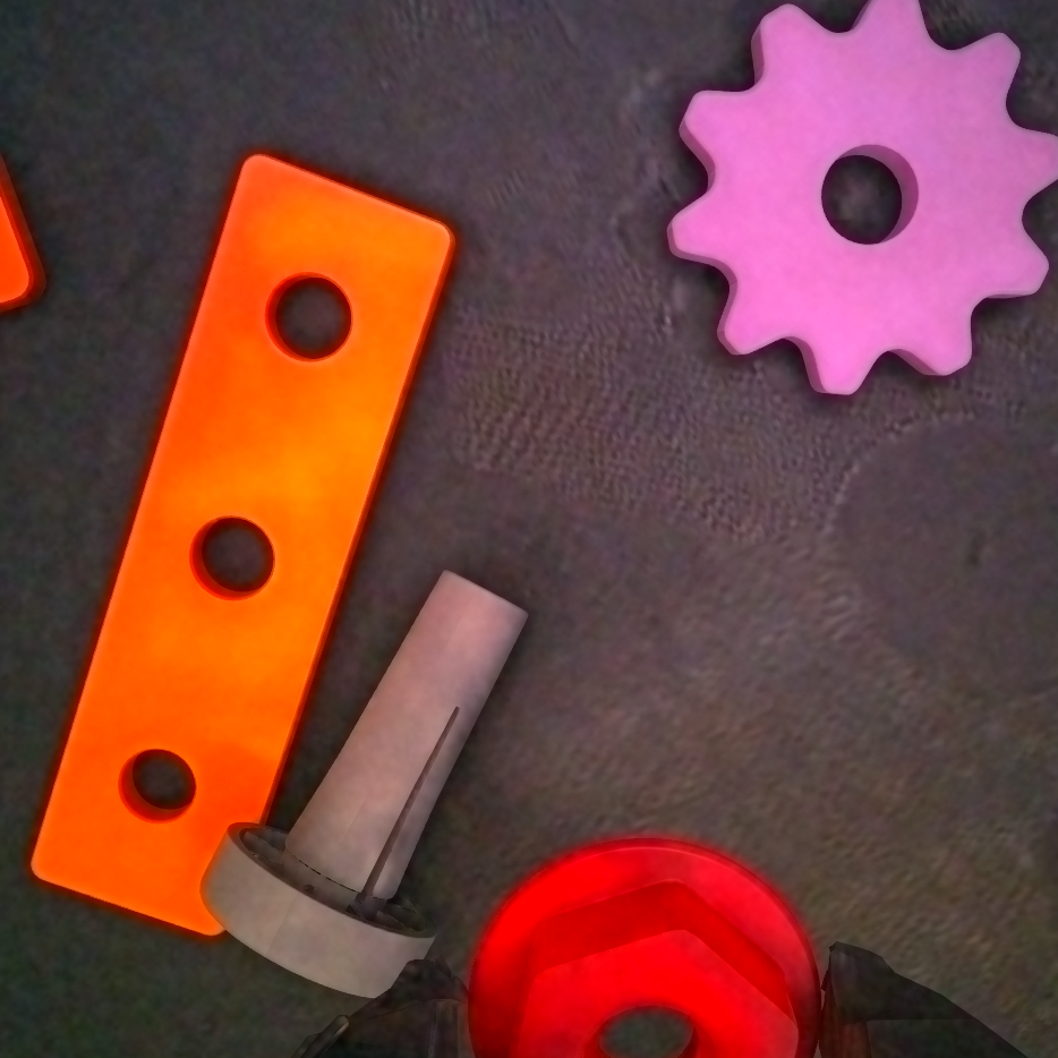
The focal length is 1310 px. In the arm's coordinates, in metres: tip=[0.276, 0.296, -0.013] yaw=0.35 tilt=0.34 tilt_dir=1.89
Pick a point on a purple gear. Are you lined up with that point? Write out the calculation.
Purple gear: pixel (770, 269)
Where the gripper would land: (616, 758)
Offset right in the image: about 0.021 m
Offset up in the image: about 0.072 m
Image right, in the arm's axes = (cos(yaw), sin(yaw)) = (cos(0.35), sin(0.35)) = (0.939, 0.343)
Image up, in the arm's axes = (-sin(yaw), cos(yaw)) = (-0.343, 0.939)
Move = offset right * image right + offset up * image up = 0.021 * (0.939, 0.343) + 0.072 * (-0.343, 0.939) = (-0.005, 0.075) m
New position = tip + move = (0.276, 0.296) + (-0.005, 0.075) = (0.271, 0.371) m
Length of the move = sqrt((-0.005)^2 + 0.075^2) = 0.075 m
Lined up (within 0.02 m)? 0.075 >= 0.02, so no
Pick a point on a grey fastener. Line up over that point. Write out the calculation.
Grey fastener: pixel (313, 915)
Where the gripper would land: (616, 758)
Offset right in the image: about -0.040 m
Offset up in the image: about -0.010 m
Image right, in the arm's axes = (cos(yaw), sin(yaw)) = (cos(0.35), sin(0.35)) = (0.939, 0.343)
Image up, in the arm's axes = (-sin(yaw), cos(yaw)) = (-0.343, 0.939)
Move = offset right * image right + offset up * image up = -0.040 * (0.939, 0.343) + (-0.010) * (-0.343, 0.939) = (-0.034, -0.023) m
New position = tip + move = (0.276, 0.296) + (-0.034, -0.023) = (0.242, 0.273) m
Length of the move = sqrt((-0.034)^2 + (-0.023)^2) = 0.041 m
Lined up before the move (within 0.02 m)? 0.041 >= 0.02, so no
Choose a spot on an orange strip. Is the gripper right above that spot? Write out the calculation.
Orange strip: pixel (242, 675)
Where the gripper would land: (616, 758)
Offset right in the image: about -0.054 m
Offset up in the image: about 0.015 m
Image right, in the arm's axes = (cos(yaw), sin(yaw)) = (cos(0.35), sin(0.35)) = (0.939, 0.343)
Image up, in the arm's axes = (-sin(yaw), cos(yaw)) = (-0.343, 0.939)
Move = offset right * image right + offset up * image up = -0.054 * (0.939, 0.343) + 0.015 * (-0.343, 0.939) = (-0.056, -0.004) m
New position = tip + move = (0.276, 0.296) + (-0.056, -0.004) = (0.220, 0.292) m
Length of the move = sqrt((-0.056)^2 + (-0.004)^2) = 0.056 m
Lined up (within 0.02 m)? 0.056 >= 0.02, so no
